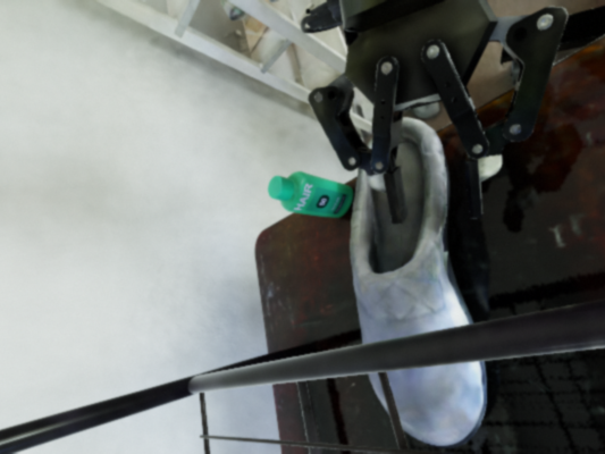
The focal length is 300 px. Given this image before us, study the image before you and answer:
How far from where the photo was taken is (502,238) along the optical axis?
21.9cm

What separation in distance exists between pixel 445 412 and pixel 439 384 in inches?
0.81

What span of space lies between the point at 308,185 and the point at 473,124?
0.492ft

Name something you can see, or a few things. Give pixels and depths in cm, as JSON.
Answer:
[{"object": "green bottle", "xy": [312, 203], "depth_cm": 29.1}, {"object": "black metal shoe rack", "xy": [602, 320], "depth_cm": 7.8}]

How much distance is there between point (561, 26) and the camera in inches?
4.94

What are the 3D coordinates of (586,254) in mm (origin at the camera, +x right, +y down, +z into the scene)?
(188, 18, 182)

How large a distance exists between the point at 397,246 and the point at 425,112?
3.363 ft

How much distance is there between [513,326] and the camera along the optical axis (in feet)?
0.311

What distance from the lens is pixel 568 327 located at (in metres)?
0.083

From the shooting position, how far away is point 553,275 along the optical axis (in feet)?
0.636

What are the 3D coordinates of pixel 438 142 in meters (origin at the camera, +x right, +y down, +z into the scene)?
(0.109, -0.067, 0.228)

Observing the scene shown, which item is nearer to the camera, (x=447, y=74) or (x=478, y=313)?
(x=447, y=74)

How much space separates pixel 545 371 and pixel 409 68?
0.723ft

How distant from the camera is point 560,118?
198 millimetres

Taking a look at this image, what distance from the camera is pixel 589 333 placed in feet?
0.261

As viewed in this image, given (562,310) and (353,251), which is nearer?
(562,310)

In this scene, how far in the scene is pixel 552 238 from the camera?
19.6 cm

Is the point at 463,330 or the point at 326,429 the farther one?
the point at 326,429
